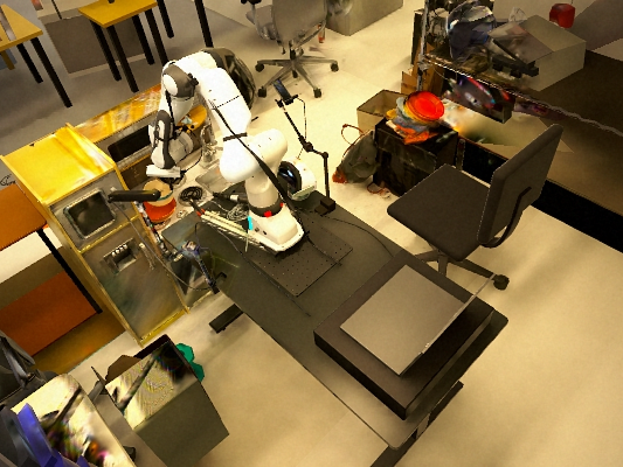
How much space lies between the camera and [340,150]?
336.8cm

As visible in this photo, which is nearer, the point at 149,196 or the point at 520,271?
the point at 149,196

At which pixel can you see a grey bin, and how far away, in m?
(160,416), 1.486 m

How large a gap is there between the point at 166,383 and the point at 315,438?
2.837 ft

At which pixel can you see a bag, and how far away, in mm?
[355,171], 2906 mm

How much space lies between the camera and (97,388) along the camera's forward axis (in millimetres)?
2251

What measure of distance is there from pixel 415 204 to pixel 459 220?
0.21 meters

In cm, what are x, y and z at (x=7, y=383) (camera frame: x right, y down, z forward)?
(-96.3, 47.6, 159.5)

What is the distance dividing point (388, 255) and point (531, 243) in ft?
4.15

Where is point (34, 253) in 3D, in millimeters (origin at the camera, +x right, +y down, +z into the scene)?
(-1631, 121, 2961)

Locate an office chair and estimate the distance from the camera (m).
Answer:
(456, 222), 2.223 m

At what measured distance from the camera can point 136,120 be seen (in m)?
2.06

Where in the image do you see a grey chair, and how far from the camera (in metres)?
[305,16], 3.490 metres

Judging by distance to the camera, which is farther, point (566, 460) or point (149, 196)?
point (566, 460)

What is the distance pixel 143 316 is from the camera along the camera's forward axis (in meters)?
2.37

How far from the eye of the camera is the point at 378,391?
144.7 centimetres

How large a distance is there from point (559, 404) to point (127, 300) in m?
1.94

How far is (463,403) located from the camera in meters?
2.16

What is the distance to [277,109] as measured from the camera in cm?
374.4

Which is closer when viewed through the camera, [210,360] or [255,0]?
[210,360]

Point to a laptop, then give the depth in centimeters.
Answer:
(383,332), 151.6 centimeters

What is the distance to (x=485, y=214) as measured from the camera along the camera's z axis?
6.110 feet
